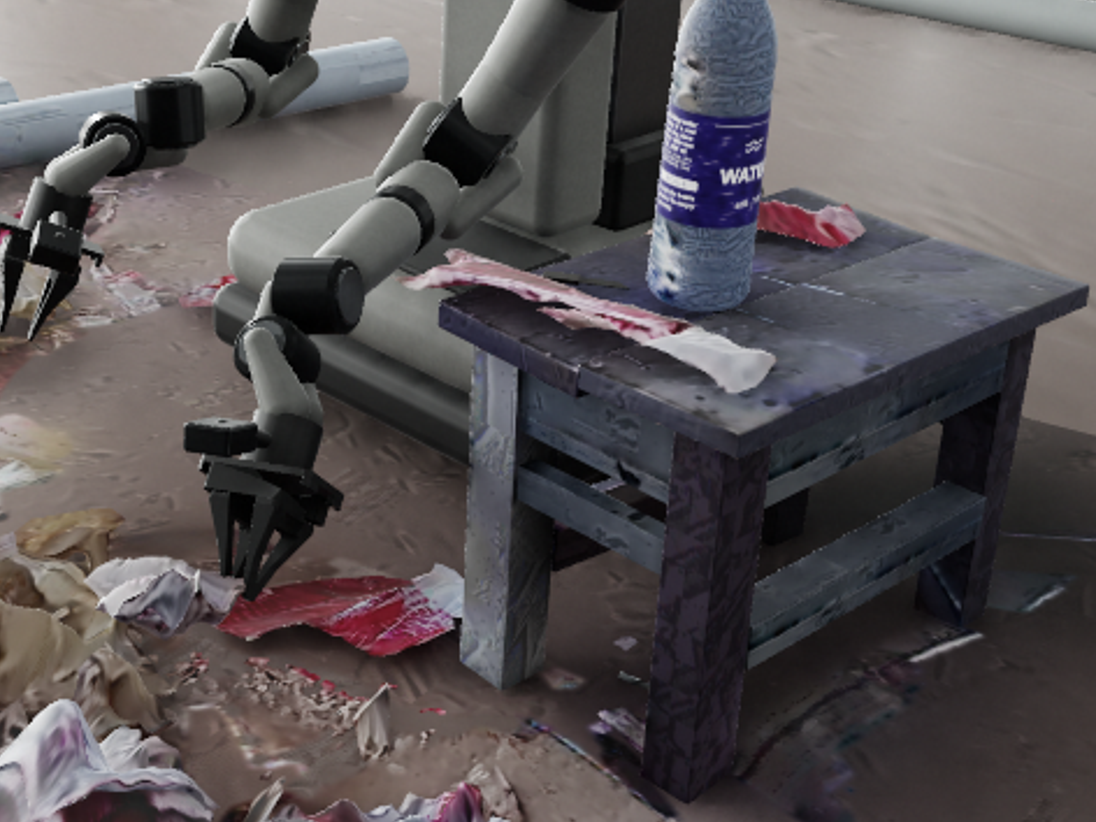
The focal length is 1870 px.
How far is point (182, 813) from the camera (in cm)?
115.9
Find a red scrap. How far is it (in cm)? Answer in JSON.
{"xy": [365, 616], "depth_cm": 158.3}
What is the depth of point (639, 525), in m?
1.360
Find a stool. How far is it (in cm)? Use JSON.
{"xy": [911, 358], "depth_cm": 134.9}
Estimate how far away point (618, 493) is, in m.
1.561
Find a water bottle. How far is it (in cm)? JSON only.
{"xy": [725, 166], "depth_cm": 137.4}
